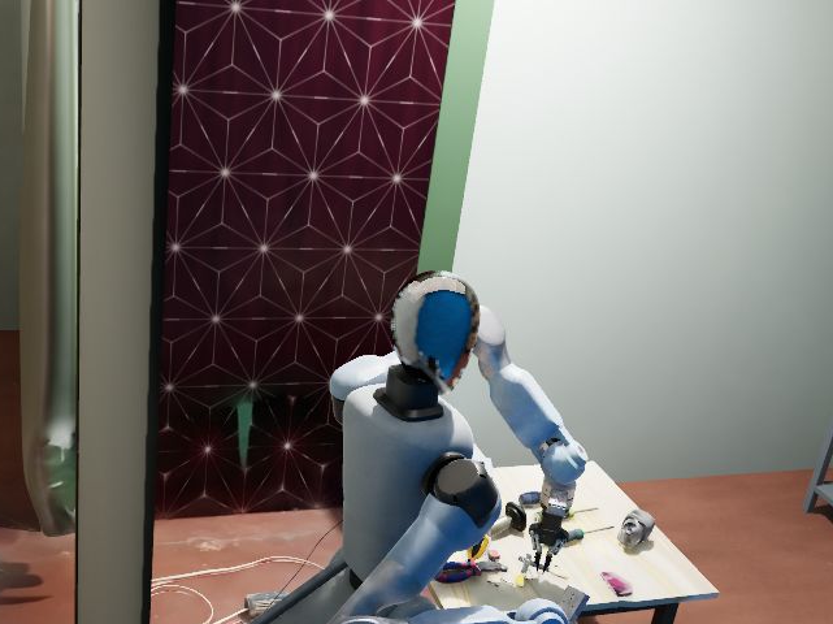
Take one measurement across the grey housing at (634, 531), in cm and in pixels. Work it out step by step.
True span ≈ 10.6 cm
Edge pixels: (626, 548), (644, 512)
Apparent span = √((644 − 626)² + (548 − 512)²) = 40 px
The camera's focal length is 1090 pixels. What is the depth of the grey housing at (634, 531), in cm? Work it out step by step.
Depth = focal length × true span / apparent span = 1090 × 10.6 / 40 = 288.9 cm
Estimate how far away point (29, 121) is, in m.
2.538
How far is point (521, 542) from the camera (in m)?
2.702
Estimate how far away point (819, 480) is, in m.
3.981
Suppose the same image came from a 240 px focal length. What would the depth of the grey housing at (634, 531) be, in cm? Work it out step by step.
Depth = focal length × true span / apparent span = 240 × 10.6 / 40 = 63.6 cm
